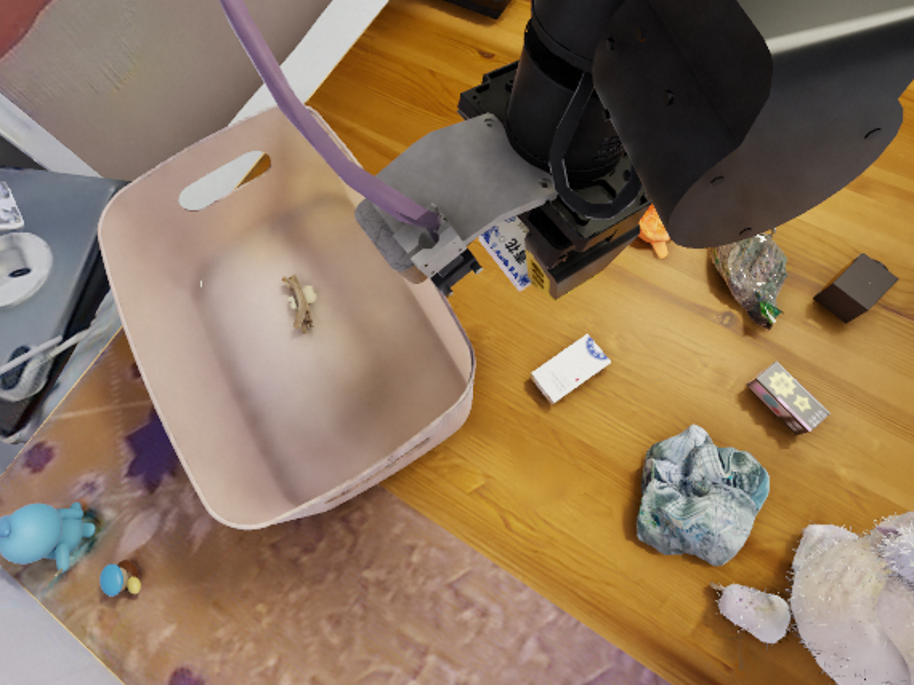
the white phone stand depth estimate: 57.7 cm
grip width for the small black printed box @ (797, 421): 2.9 cm
